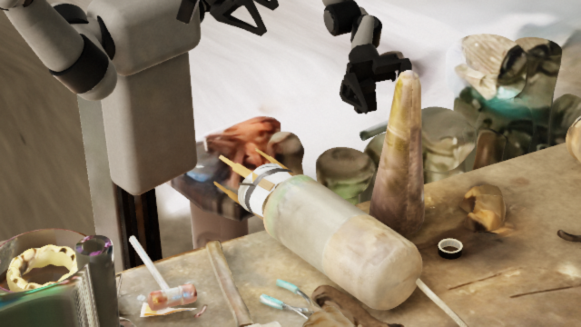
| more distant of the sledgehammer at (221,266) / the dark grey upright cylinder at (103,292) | the sledgehammer |
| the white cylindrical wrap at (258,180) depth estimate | 2.4 m |
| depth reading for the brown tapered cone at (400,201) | 2.4 m |
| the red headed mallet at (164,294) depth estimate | 2.3 m |
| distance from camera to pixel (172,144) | 2.6 m |
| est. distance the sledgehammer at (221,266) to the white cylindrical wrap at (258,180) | 0.2 m |
